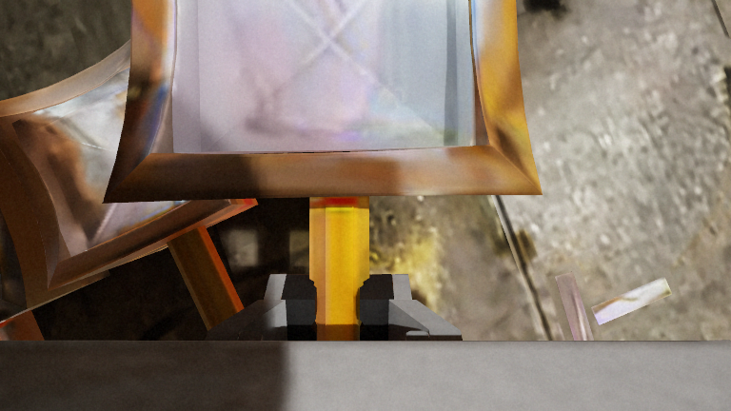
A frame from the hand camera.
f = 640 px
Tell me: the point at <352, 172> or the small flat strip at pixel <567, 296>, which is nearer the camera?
It's the point at <352, 172>.
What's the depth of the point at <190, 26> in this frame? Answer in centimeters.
Depth: 15.4 centimeters.
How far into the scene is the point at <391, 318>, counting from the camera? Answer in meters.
The depth is 0.176 meters.
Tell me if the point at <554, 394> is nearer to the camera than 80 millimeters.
no
